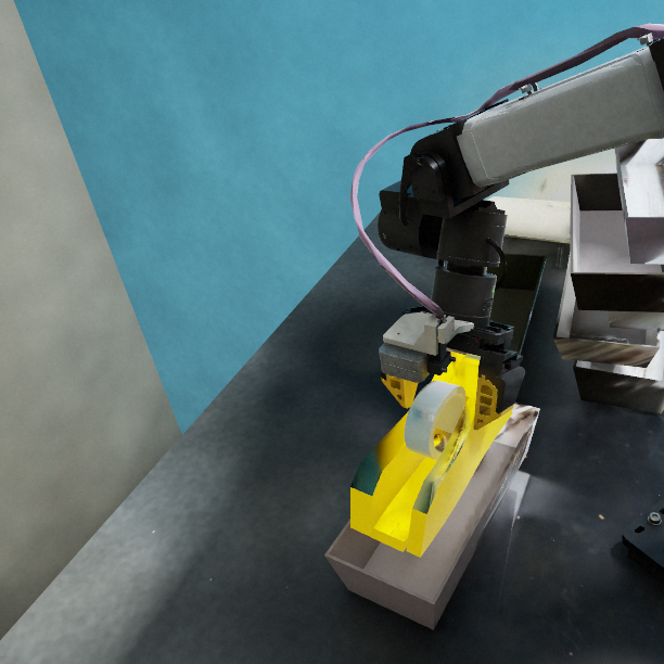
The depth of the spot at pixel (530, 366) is 87.2 centimeters.
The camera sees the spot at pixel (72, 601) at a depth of 68.4 centimeters.
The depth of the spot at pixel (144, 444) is 207.7 centimeters.
